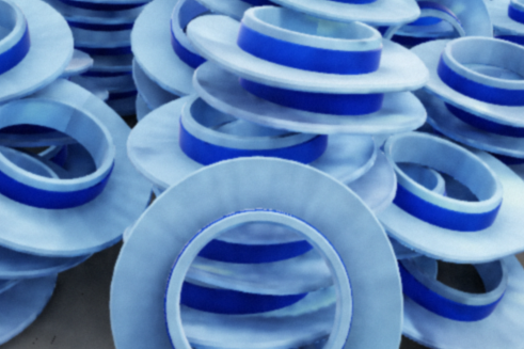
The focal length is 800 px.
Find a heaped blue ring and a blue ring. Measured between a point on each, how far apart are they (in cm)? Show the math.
Heaped blue ring: pixel (289, 51), depth: about 41.1 cm
Blue ring: pixel (310, 204), depth: about 37.7 cm
Difference across the image: about 7.5 cm
Depth difference = 41.1 - 37.7 = 3.4 cm
Total distance = sqrt(difference across the image^2 + depth difference^2) = sqrt(7.5^2 + 3.4^2) = 8.2 cm
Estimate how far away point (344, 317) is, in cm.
35.1
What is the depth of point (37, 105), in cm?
48.4
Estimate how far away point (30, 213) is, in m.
0.435
